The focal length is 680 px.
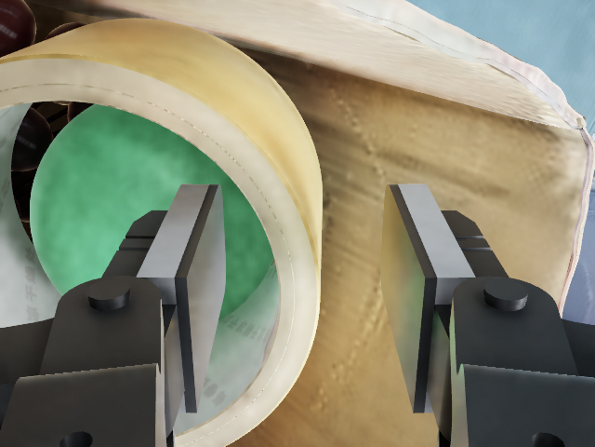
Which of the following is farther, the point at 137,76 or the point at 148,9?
the point at 148,9

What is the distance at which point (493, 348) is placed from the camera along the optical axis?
7.2 centimetres

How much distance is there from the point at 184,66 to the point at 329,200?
7.1cm

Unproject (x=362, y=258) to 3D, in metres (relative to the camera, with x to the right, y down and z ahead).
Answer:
(0.017, 0.009, 0.178)

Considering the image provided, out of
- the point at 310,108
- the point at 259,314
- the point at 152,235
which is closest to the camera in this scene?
the point at 152,235

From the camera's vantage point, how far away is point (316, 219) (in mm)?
138

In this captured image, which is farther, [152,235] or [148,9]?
[148,9]

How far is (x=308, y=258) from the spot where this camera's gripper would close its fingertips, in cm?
0.5

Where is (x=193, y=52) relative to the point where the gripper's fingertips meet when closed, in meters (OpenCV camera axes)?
(-0.022, -0.039, 0.017)

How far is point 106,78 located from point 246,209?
5.1 centimetres

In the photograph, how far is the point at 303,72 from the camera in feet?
0.644

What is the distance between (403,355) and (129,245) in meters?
0.046

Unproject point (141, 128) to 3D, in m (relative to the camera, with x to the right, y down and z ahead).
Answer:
(-0.035, -0.021, 0.151)

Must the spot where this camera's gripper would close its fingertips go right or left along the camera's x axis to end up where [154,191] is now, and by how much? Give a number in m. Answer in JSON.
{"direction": "left", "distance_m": 0.032}

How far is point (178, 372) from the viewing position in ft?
0.298

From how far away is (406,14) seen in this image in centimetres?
9.2

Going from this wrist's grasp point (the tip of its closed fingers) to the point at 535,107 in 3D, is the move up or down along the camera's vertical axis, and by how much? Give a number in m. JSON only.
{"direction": "up", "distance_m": 0.026}

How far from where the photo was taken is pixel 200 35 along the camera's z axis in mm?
155

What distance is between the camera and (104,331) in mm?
75

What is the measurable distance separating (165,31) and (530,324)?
0.341 feet

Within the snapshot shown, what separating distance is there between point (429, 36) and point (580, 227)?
0.067 m

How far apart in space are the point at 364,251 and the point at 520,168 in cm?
4.6

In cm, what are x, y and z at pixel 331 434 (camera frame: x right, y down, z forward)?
(0.9, 5.5, 17.9)

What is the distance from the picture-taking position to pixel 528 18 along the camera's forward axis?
0.357 meters

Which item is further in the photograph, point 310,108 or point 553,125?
point 310,108

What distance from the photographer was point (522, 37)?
36.0cm

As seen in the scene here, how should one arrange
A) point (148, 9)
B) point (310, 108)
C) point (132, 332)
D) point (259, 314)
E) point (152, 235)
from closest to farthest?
1. point (132, 332)
2. point (152, 235)
3. point (148, 9)
4. point (259, 314)
5. point (310, 108)
